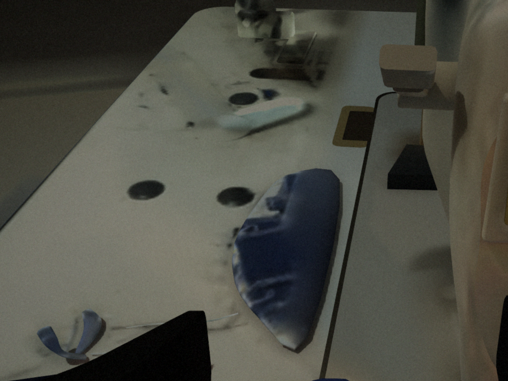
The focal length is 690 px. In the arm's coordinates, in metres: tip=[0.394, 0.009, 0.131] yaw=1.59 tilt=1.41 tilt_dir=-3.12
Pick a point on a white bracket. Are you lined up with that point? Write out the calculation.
White bracket: pixel (402, 70)
Spot straight below the gripper: below the picture
Offset right in the picture ≈ 0.012 m
Offset up in the picture ≈ 0.076 m
Picture right, in the arm's axes = (cos(yaw), sin(yaw)) = (cos(1.59), sin(1.59)) = (-0.019, 1.000)
Picture up, in the arm's axes = (-sin(yaw), cos(yaw)) = (-1.000, -0.019)
Move = offset right × picture right + offset up × picture up = 0.012 × (-0.019, 1.000) + 0.076 × (-1.000, -0.019) = (-0.076, 0.011) m
Goal = tip + move = (0.394, 0.009) + (-0.076, 0.011) = (0.318, 0.020) m
Distance to move = √((-0.076)² + 0.011²) = 0.077 m
Lined up (within 0.02 m)? 0.077 ≥ 0.02, so no
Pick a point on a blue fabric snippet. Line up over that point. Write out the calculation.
Blue fabric snippet: pixel (48, 341)
Spot straight below the gripper: below the picture
Offset right in the picture ≈ -0.152 m
Offset up in the picture ≈ 0.170 m
Picture right, in the arm's axes = (cos(yaw), sin(yaw)) = (cos(1.59), sin(1.59)) = (-0.019, 1.000)
Picture up, in the arm's axes = (-sin(yaw), cos(yaw)) = (-1.000, -0.019)
Move = offset right × picture right + offset up × picture up = -0.152 × (-0.019, 1.000) + 0.170 × (-1.000, -0.019) = (-0.167, -0.155) m
Goal = tip + move = (0.394, 0.009) + (-0.167, -0.155) = (0.227, -0.146) m
Distance to move = √((-0.167)² + (-0.155)²) = 0.228 m
Lined up before the move (within 0.02 m)? 0.228 ≥ 0.02, so no
